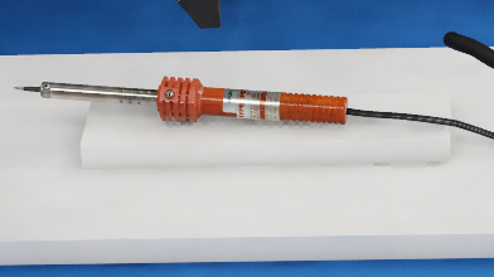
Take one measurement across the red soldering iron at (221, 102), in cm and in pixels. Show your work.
True size ≈ 19.6 cm
Edge pixels: (21, 86), (345, 112)
Size in pixels = sqrt((345 - 21)^2 + (112 - 86)^2) = 325 px
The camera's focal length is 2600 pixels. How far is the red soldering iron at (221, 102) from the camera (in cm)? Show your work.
Depth = focal length * true size / size in pixels = 2600 * 19.6 / 325 = 156.8 cm
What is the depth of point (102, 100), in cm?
154.8
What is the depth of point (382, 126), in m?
1.536
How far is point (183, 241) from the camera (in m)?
1.475
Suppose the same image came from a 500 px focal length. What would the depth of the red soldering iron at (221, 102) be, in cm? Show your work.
Depth = focal length * true size / size in pixels = 500 * 19.6 / 325 = 30.2 cm
